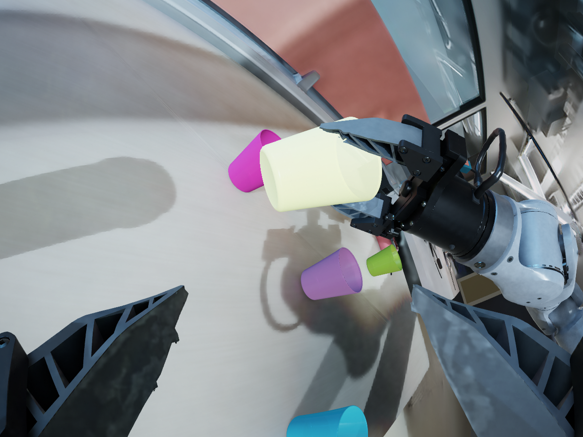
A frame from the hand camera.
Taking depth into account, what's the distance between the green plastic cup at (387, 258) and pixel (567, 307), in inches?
18.0 inches

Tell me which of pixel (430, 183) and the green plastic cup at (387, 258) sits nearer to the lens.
pixel (430, 183)

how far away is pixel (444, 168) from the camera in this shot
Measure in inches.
6.8 inches

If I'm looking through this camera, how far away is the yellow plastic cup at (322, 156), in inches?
7.5 inches

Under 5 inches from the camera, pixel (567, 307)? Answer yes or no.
no

